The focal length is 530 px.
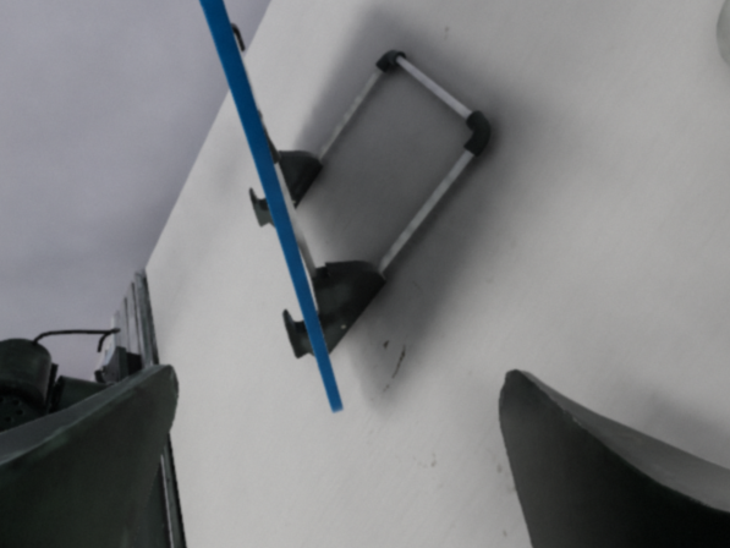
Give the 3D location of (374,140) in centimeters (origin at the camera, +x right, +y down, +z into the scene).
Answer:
(0.7, -9.5, 37.2)

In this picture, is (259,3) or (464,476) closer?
(464,476)

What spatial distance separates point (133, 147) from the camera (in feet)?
2.64

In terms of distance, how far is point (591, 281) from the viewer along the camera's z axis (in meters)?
0.20

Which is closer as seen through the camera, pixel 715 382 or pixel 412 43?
pixel 715 382

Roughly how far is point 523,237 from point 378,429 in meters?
0.12

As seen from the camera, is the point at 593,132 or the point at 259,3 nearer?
the point at 593,132

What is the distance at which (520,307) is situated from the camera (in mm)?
226

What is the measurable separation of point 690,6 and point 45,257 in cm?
87.7

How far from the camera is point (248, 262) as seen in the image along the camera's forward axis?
1.592 feet

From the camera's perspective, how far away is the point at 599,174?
8.49 inches

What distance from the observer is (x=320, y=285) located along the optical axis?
0.29m

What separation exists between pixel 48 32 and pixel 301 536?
2.406ft

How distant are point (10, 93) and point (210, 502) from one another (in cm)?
64.1

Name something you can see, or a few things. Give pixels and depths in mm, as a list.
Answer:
- whiteboard stand (335, 283): 295 mm

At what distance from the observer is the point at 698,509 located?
68mm

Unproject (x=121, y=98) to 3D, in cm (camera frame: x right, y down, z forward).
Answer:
(-35.7, -25.7, 76.9)

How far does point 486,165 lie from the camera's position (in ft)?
0.89
